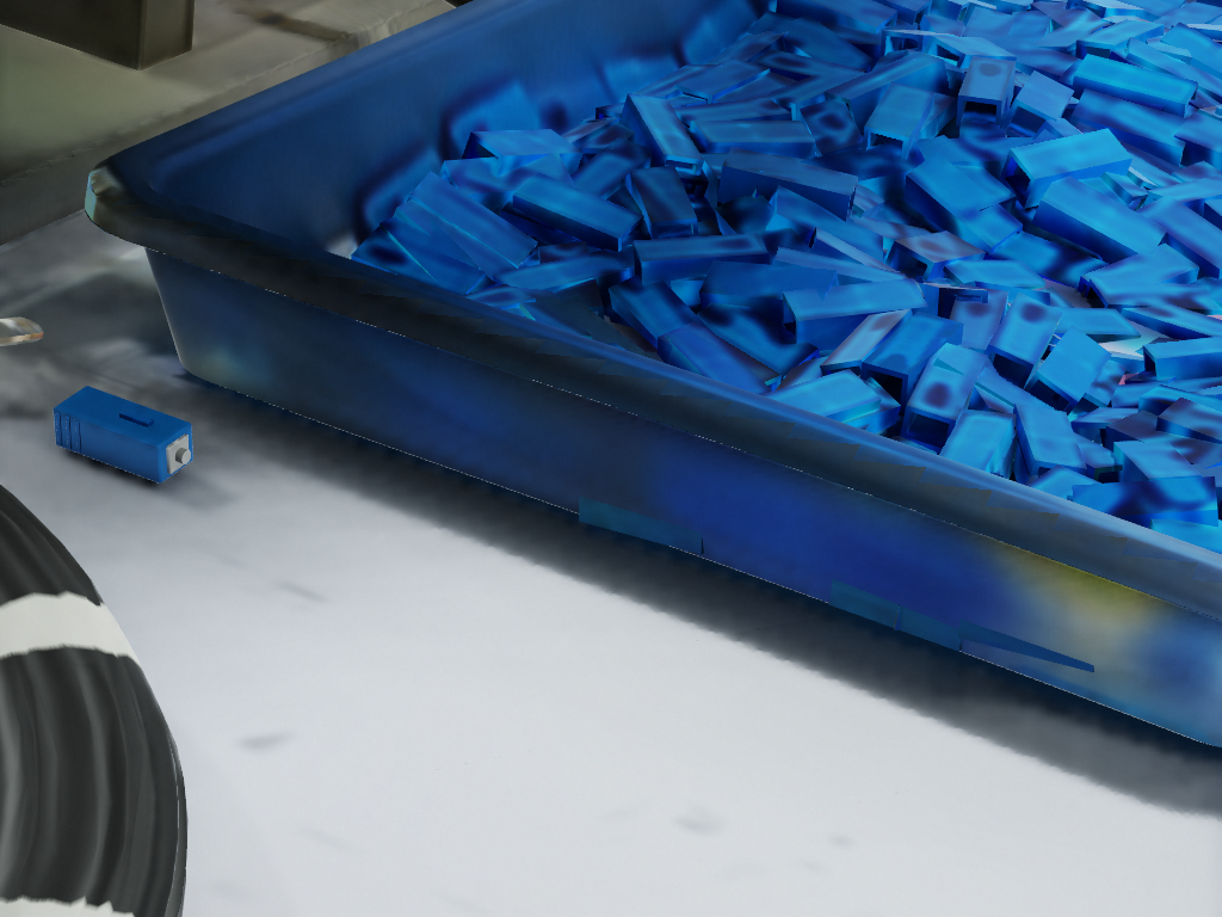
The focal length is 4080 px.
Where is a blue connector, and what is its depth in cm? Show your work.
Position in the image: (121, 429)
Edge pixels: (53, 408), (193, 459)
Span in the image = √((193 - 53)² + (459 - 408)²) = 149 px
Physical span ≈ 2.5 cm
Depth = focal length × physical span / span in the image = 4080 × 2.5 / 149 = 68.5 cm
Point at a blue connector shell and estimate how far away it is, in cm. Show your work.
Position in the image: (833, 186)
Edge pixels: (720, 173), (854, 195)
Span in the image = √((854 - 720)² + (195 - 173)²) = 136 px
Physical span ≈ 2.5 cm
Depth = focal length × physical span / span in the image = 4080 × 2.5 / 136 = 75.0 cm
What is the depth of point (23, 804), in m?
0.524
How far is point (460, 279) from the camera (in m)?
0.724
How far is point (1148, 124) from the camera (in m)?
0.805
